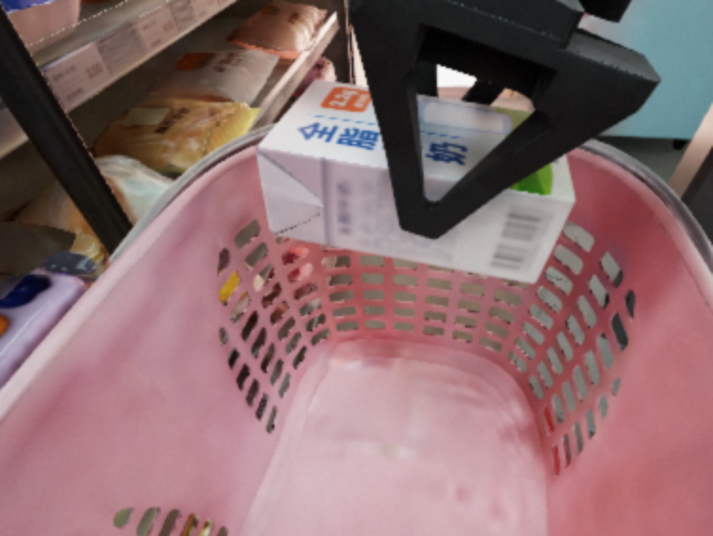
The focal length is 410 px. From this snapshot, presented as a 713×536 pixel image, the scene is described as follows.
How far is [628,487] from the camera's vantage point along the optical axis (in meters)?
0.211

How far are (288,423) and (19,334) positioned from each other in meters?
0.215

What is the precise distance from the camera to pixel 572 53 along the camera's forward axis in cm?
7.9

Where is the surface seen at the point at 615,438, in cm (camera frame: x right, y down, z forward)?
(16.1, 10.6, 23.4)

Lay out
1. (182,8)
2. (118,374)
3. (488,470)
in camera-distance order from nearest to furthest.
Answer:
1. (118,374)
2. (488,470)
3. (182,8)

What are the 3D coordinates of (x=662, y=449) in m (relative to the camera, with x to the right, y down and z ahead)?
(0.155, 0.092, 0.188)

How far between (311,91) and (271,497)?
0.326 m

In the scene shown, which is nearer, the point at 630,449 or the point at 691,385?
the point at 691,385

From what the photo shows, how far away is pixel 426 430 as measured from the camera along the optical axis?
0.378m

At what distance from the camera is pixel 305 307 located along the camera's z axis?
89.9 cm

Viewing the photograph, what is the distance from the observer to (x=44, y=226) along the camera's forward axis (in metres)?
0.392

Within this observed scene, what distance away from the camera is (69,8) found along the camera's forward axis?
0.340 m

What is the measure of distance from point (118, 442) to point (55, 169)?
20.6 centimetres

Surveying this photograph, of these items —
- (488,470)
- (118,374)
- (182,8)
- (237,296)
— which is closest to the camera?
(118,374)

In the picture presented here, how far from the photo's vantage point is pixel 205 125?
1.809 ft

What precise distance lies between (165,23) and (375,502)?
49.1 cm

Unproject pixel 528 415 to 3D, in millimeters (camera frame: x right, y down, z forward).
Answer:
(168, 143, 371)

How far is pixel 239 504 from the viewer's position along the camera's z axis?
1.049 feet

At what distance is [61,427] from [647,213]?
1.029 ft

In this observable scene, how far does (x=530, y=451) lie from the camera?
352 mm

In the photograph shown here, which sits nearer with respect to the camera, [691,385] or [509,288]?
[691,385]

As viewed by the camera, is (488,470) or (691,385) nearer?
(691,385)

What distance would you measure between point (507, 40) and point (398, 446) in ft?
1.178
